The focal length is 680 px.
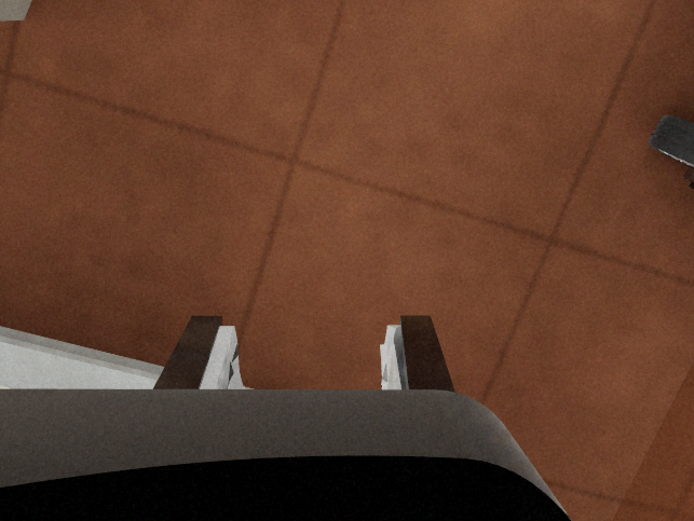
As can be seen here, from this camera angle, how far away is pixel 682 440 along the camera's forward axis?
1.144 m

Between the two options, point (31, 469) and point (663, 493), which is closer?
point (31, 469)

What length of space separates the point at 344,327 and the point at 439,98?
1.222 ft

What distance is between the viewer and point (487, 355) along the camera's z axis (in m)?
1.072

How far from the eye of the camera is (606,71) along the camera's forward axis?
92.1cm

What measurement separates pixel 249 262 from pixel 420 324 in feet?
3.010

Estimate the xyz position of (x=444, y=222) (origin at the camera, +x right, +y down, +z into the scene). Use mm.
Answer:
(143, -56, 991)

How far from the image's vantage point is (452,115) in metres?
0.935

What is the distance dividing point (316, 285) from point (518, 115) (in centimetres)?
38.3

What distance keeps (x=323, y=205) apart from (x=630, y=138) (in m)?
0.453

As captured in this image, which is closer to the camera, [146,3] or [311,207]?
[146,3]

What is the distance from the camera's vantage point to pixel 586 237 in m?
1.008

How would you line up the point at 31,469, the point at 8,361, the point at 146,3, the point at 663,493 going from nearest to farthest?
the point at 31,469
the point at 146,3
the point at 8,361
the point at 663,493

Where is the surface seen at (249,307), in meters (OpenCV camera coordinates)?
(-0.146, 0.070, 1.028)

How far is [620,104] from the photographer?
3.077 feet

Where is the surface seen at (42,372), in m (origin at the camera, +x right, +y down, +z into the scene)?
(-0.427, 0.156, 0.970)

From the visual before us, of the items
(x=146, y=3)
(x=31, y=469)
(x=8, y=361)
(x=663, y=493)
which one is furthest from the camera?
(x=663, y=493)

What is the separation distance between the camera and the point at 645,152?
0.965 meters

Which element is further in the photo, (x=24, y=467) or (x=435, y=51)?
(x=435, y=51)

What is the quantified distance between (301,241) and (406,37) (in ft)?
1.068

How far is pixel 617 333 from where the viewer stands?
1.068m

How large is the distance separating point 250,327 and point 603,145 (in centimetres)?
58.6

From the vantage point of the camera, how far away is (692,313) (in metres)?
1.060
